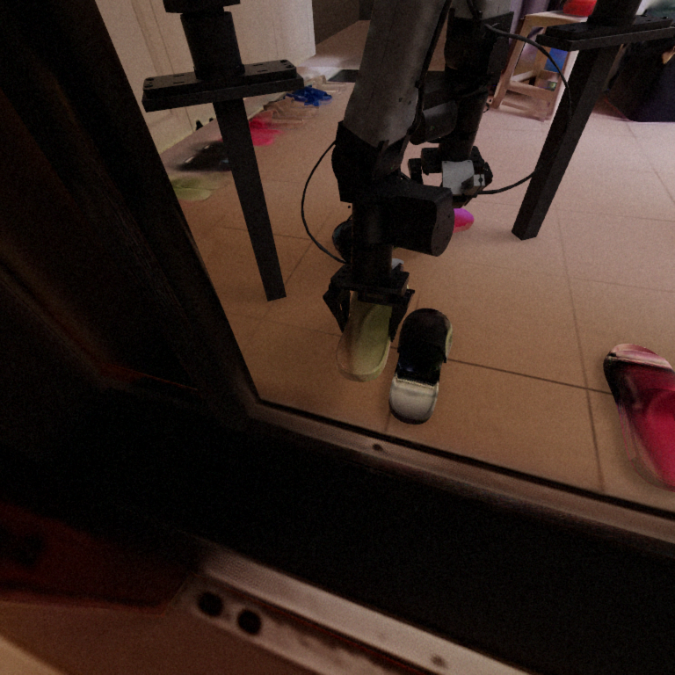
<question>The spot at pixel [112, 16] — depth? Reply in plain English.</question>
<answer>Depth: 80.6 cm.</answer>
<question>What distance is the spot at pixel [461, 226] from the camera at? Reply in plain English.</question>
<answer>The depth is 83.6 cm.</answer>
<question>Of the spot at pixel [555, 161] and the black slipper located at [432, 329], which one is farther from the camera? Reply in plain English.</question>
<answer>The spot at pixel [555, 161] is farther.</answer>
<question>If I'm looking through this camera, how far away is the spot at pixel [237, 182]? Reply in plain English.</question>
<answer>Roughly 55.1 cm from the viewpoint.</answer>
<question>Does the gap between the lens and the spot at pixel [433, 113] exceed 67 cm? Write 1 for yes and 0 for no.</question>
<answer>0</answer>
<question>How far would I have to move to get from the spot at pixel [400, 182] to the black slipper located at [432, 329] in a straight line? Reply in plain English.</question>
<answer>Around 27.2 cm.</answer>
<question>Camera-to-spot at pixel [361, 119] range? Reply in plain English.</question>
<answer>About 33.7 cm.</answer>
